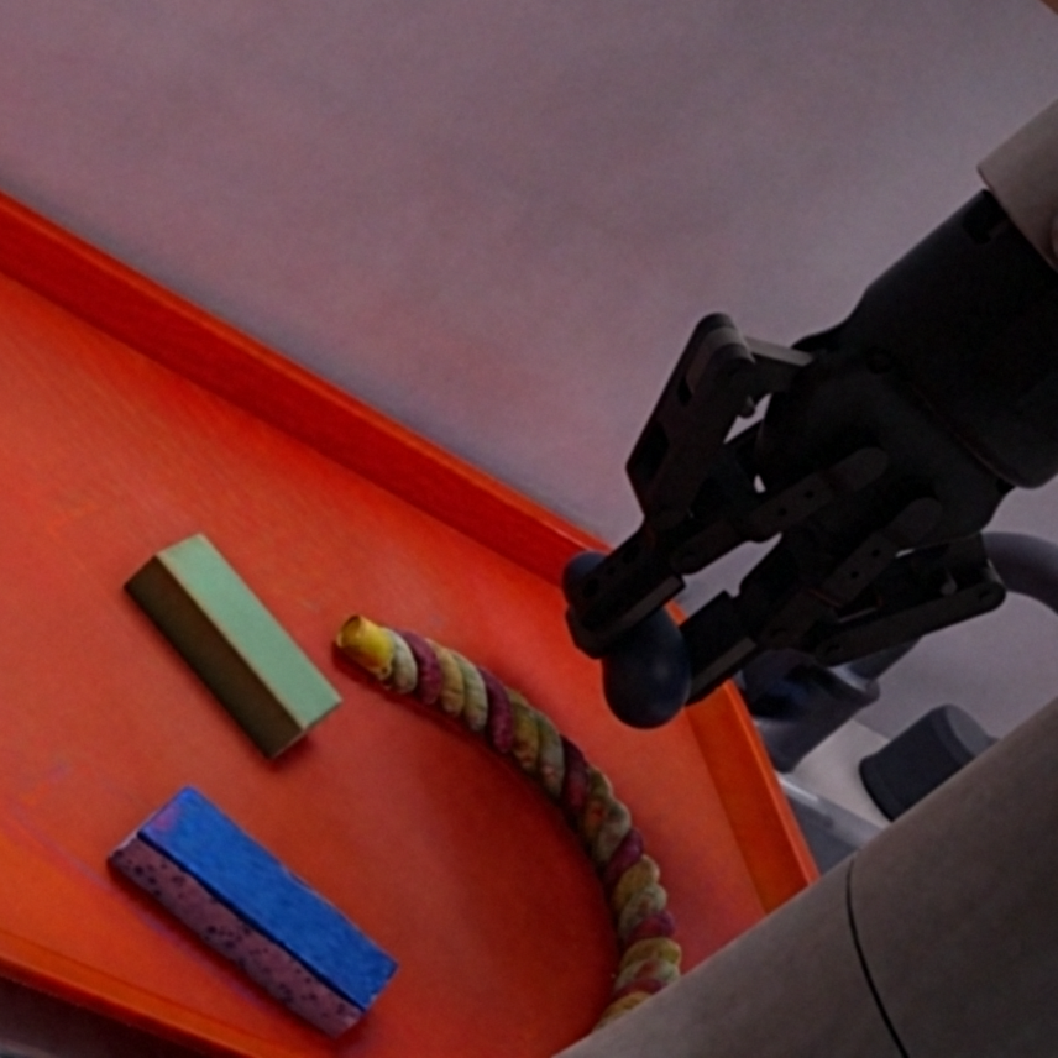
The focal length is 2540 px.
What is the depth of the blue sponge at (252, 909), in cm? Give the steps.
Actual size ~ 6.9 cm
Edges: (146, 819), (368, 1007)
Size in the image = sqrt((368 - 146)**2 + (1007 - 819)**2) = 291 px
Depth = focal length * actual size / size in the image = 2540 * 6.9 / 291 = 60.2 cm
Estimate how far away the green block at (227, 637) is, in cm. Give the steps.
Actual size ~ 6.1 cm
Edges: (157, 553), (307, 732)
Size in the image = sqrt((307 - 157)**2 + (732 - 553)**2) = 234 px
Depth = focal length * actual size / size in the image = 2540 * 6.1 / 234 = 66.2 cm
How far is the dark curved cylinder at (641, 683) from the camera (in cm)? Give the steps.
Actual size ~ 3.1 cm
Edges: (610, 710), (686, 647)
Size in the image = sqrt((686 - 610)**2 + (710 - 647)**2) = 99 px
Depth = focal length * actual size / size in the image = 2540 * 3.1 / 99 = 79.5 cm
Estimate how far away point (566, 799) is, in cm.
75.4
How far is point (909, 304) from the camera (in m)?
0.697
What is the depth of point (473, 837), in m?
0.713
